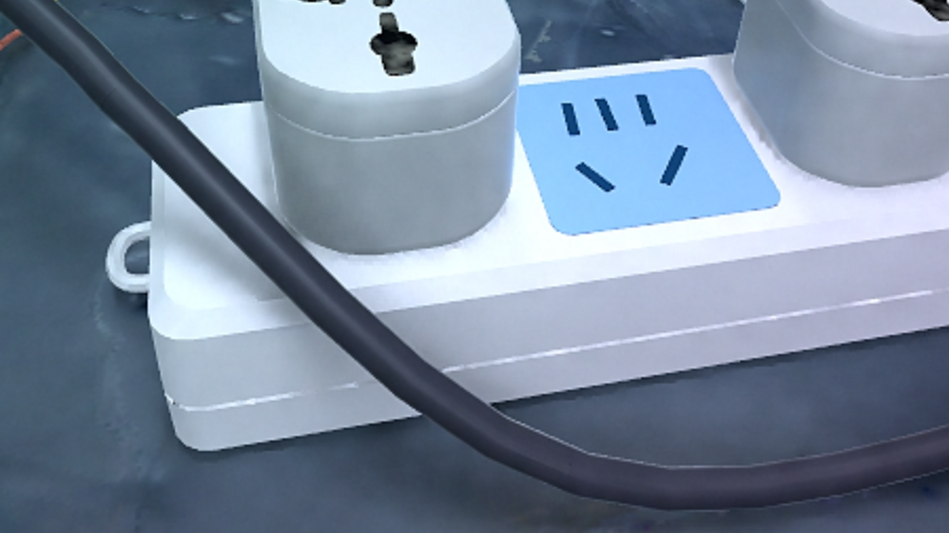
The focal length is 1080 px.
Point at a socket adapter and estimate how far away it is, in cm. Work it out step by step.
Position in the image: (342, 32)
Edges: (263, 112), (518, 90)
Apparent span = √((518 − 263)² + (112 − 90)²) = 256 px
Actual span ≈ 3.5 cm
Depth = focal length × actual span / apparent span = 1080 × 3.5 / 256 = 14.8 cm
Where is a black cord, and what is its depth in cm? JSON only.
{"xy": [775, 477], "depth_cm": 15.4}
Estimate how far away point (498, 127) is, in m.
0.150
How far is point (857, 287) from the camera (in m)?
0.177
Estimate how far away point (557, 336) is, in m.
0.166
